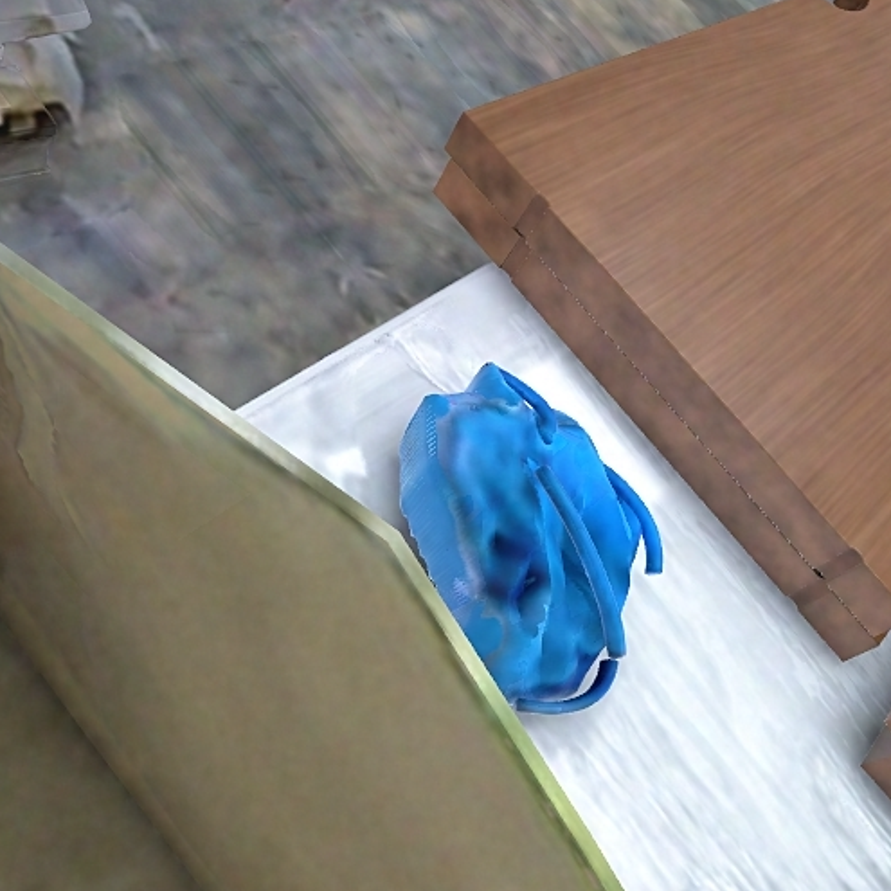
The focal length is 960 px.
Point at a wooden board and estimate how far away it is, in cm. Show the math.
Position in the image: (533, 285)
Opposite edges: (437, 182), (869, 650)
Size in pixels = sqrt((869 - 437)**2 + (650 - 182)**2) = 637 px
True size ~ 31.7 cm
Distance = focal length * true size / size in pixels = 960 * 31.7 / 637 = 47.8 cm
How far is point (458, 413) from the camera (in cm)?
37.4
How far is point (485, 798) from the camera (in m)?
0.189
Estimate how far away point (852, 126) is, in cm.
62.0
